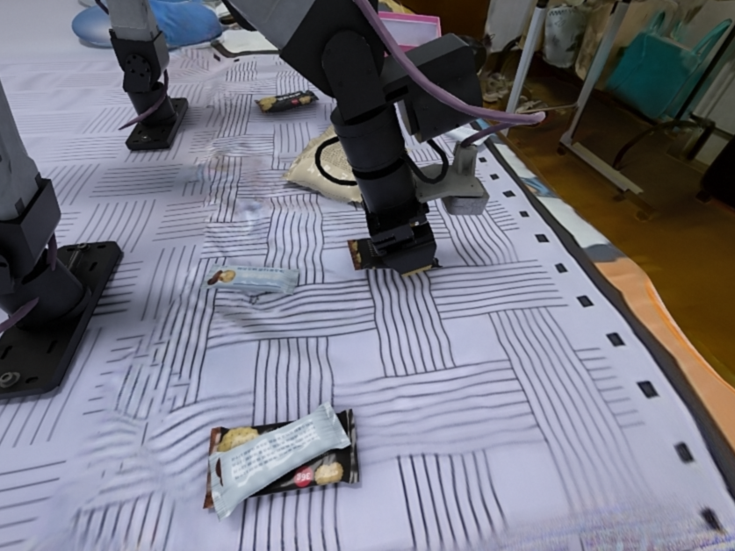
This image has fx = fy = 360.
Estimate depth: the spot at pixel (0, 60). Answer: Around 0.975m.
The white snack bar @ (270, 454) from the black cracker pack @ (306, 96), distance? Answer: Around 0.723m, point to point.
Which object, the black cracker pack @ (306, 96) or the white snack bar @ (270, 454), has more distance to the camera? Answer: The black cracker pack lies farther out.
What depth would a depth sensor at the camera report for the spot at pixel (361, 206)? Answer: 0.533m from the camera.
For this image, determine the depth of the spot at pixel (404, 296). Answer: Approximately 0.417m.
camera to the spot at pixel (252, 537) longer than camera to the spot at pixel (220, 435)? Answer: no
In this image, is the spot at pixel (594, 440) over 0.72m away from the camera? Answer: no
